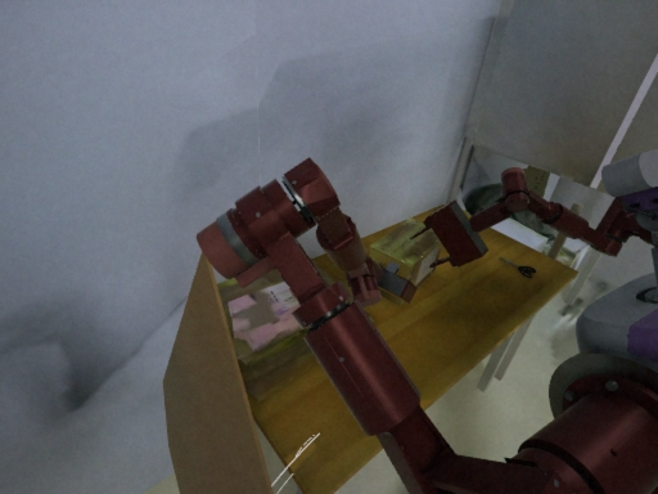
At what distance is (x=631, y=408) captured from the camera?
393 mm

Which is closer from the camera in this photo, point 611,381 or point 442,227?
point 611,381

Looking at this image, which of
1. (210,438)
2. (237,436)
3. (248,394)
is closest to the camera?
(237,436)

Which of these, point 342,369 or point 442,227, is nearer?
point 342,369

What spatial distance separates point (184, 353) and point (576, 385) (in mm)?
678

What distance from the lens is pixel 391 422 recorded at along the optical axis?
36.9 centimetres

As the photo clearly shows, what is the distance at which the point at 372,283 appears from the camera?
2.402 feet

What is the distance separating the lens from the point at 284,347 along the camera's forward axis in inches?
36.94

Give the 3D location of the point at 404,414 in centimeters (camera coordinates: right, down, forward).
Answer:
(7.4, 16.5, 37.1)

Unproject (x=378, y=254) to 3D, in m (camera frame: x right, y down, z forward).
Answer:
(0.146, 0.021, 1.111)

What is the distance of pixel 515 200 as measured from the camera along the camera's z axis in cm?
87.1

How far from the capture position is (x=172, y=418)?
899mm

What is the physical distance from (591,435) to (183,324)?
0.676 metres

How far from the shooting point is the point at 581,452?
1.149 ft

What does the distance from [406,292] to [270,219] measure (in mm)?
547

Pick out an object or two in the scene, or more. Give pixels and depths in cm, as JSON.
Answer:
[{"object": "large brown cardboard sheet", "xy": [207, 458], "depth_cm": 74.6}]

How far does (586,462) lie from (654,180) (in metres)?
0.327

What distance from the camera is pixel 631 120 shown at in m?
1.126
